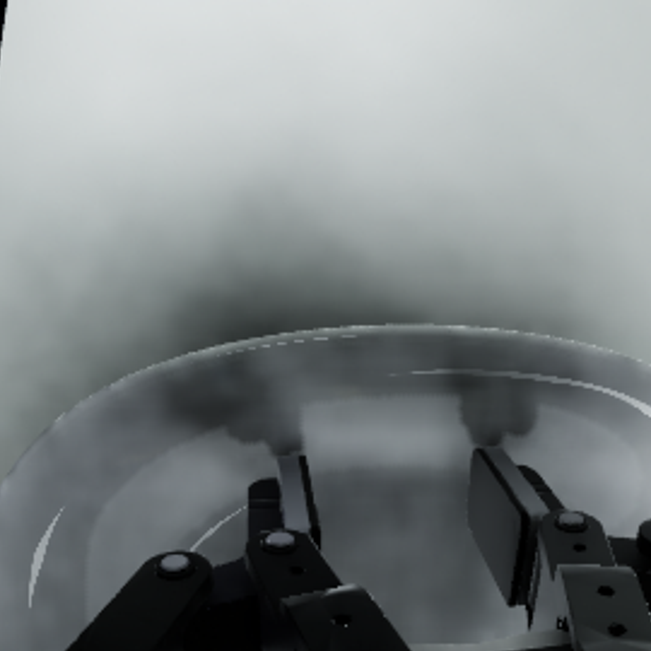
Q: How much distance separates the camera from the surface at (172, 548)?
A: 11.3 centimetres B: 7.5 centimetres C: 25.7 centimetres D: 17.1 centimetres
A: D
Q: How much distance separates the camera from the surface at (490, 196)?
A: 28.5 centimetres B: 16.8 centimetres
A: B
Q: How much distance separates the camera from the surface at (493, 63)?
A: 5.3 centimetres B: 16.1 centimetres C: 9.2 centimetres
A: B
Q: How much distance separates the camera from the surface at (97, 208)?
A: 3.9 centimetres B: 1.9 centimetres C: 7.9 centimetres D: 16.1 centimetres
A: D
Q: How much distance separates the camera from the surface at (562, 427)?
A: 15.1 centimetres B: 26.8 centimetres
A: A
